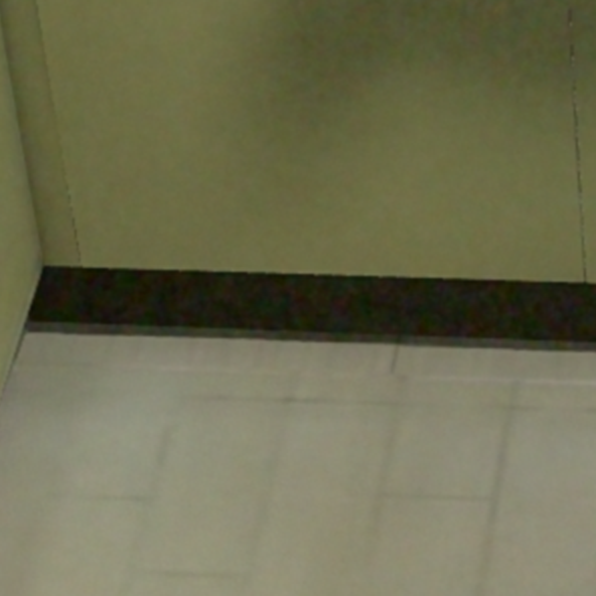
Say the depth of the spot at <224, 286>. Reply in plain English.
Its depth is about 366 cm.
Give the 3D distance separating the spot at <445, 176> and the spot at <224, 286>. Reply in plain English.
Close to 30 cm.
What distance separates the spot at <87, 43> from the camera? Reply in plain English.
The spot at <87, 43> sits about 341 cm away.
